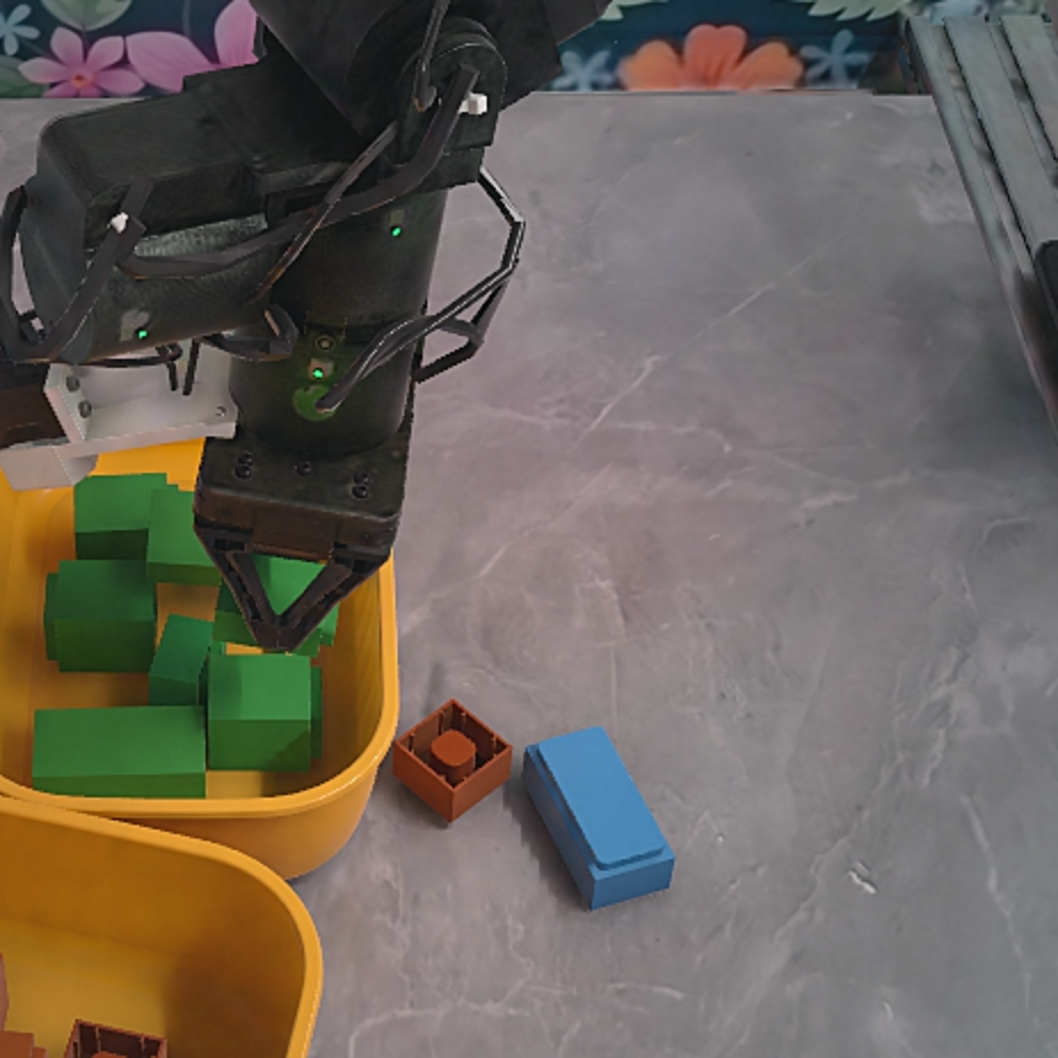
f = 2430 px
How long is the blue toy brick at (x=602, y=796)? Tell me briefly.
Looks like 0.066 m.
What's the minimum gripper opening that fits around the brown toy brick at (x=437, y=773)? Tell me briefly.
Around 0.037 m, I'd say.
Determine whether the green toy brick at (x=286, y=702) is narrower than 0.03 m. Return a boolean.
false
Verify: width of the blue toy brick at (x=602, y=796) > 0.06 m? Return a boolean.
false
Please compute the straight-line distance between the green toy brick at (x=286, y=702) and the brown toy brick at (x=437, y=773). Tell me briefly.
~0.063 m
